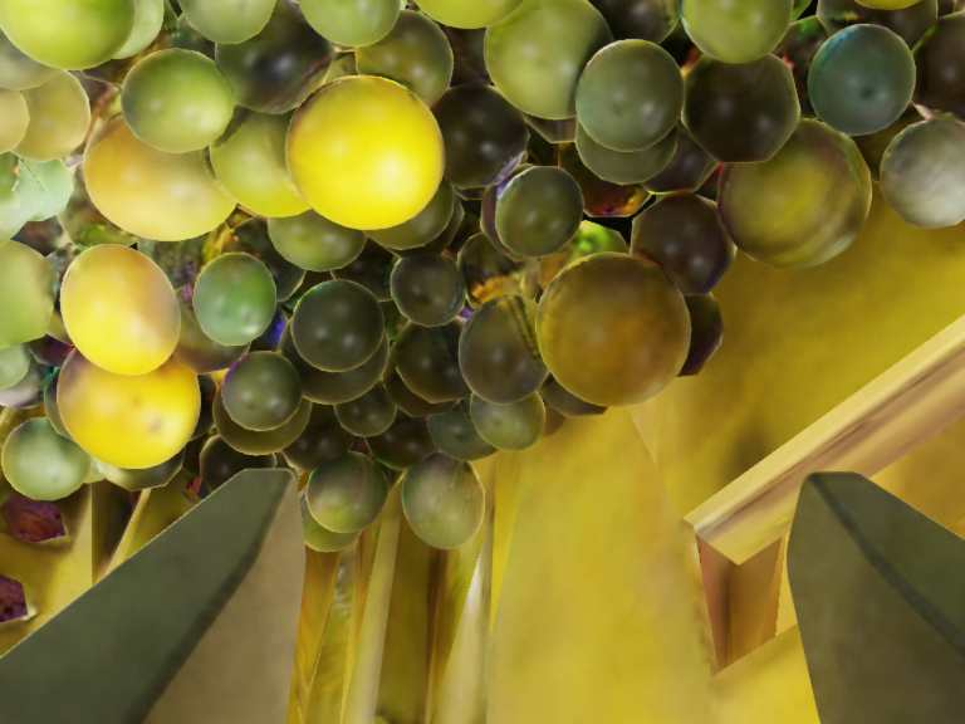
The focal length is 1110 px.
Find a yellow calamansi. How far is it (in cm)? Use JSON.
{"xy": [370, 179], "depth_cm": 18.1}
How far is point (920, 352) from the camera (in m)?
0.18
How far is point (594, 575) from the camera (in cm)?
21.4
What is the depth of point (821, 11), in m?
0.18
